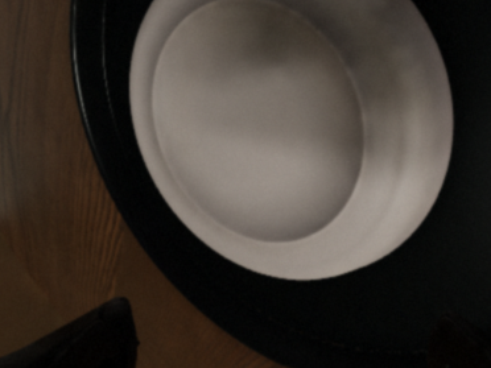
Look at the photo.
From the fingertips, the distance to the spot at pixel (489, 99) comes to 131 mm.
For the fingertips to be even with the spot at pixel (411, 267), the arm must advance 112 mm.
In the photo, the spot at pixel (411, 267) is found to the right of the gripper.
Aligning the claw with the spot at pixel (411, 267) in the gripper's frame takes 62 mm to the right and 64 mm down.
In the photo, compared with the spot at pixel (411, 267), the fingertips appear lower.
